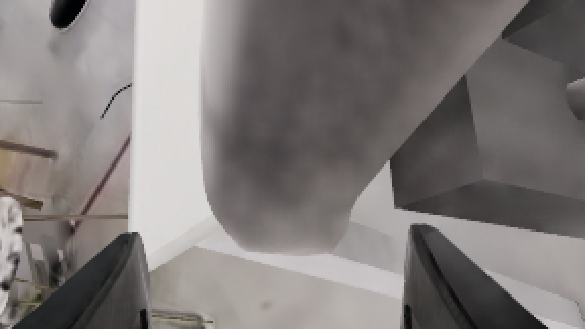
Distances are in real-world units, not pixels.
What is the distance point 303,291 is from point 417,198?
1325 millimetres

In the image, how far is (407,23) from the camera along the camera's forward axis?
41mm

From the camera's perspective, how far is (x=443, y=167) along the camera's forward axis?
0.219 ft

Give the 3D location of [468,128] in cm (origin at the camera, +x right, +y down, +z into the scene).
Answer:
(1.8, -0.4, 6.5)

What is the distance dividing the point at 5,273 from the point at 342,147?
4.702ft

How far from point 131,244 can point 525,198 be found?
2.19 inches

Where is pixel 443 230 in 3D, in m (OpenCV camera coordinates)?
(0.280, 0.119, 1.158)

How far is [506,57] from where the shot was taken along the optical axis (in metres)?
0.072

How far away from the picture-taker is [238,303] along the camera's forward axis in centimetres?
150.8

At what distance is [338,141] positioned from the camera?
2.45 inches

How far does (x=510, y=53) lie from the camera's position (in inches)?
2.86

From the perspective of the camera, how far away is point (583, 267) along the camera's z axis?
96.3 cm

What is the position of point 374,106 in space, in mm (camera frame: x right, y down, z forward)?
(7, -5, 54)

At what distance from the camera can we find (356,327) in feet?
4.060

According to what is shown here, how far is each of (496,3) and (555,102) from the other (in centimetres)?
4.0

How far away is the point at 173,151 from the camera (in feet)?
1.545

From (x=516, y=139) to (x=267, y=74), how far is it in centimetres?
3.4

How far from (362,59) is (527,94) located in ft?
0.111

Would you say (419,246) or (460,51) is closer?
(460,51)
